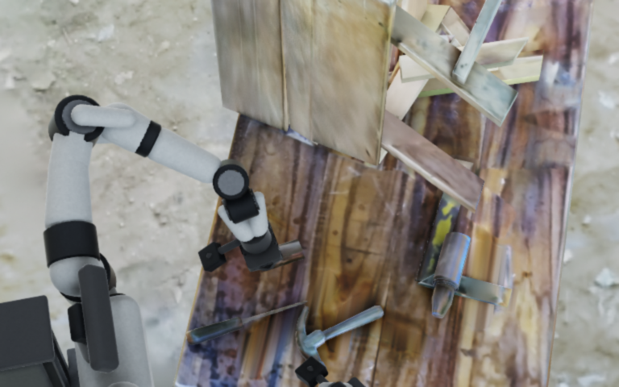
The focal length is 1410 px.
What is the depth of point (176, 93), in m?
3.86
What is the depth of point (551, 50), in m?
3.02
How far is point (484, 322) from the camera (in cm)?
272.3
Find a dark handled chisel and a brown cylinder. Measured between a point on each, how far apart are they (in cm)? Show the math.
Dark handled chisel: at (197, 336), depth ≈ 268.6 cm
Brown cylinder: at (458, 245), depth ≈ 273.5 cm
Offset across the image ≈ 53.2 cm
Depth offset = 273.5 − 268.6 = 4.9 cm
Distance = √(offset across the image² + depth offset²) = √(53.2² + 4.9²) = 53.4 cm
